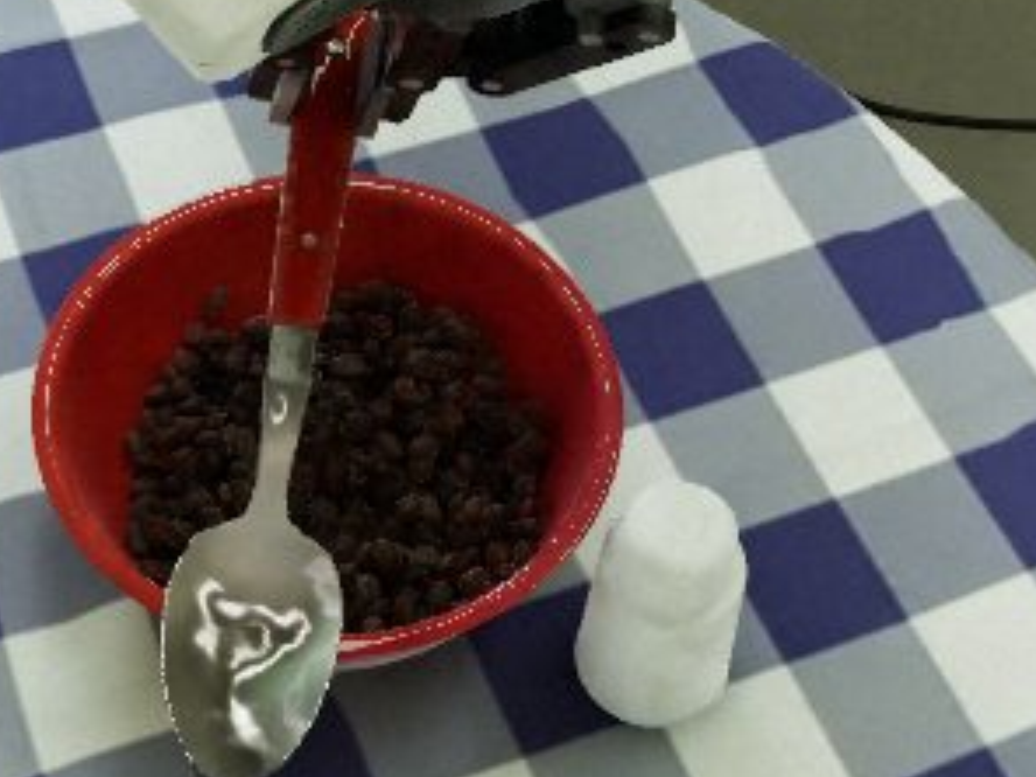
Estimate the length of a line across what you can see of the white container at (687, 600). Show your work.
Actual size ~ 4.0 cm
Edges: (591, 585), (738, 622)
Size in the image = sqrt((738 - 591)**2 + (622 - 585)**2) = 152 px
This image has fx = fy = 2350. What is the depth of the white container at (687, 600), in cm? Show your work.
Depth = focal length * actual size / size in the image = 2350 * 4.0 / 152 = 61.8 cm
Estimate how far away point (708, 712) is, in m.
0.65
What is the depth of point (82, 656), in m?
0.66
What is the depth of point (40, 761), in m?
0.64
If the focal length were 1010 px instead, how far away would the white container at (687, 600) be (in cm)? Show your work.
Depth = focal length * actual size / size in the image = 1010 * 4.0 / 152 = 26.6 cm
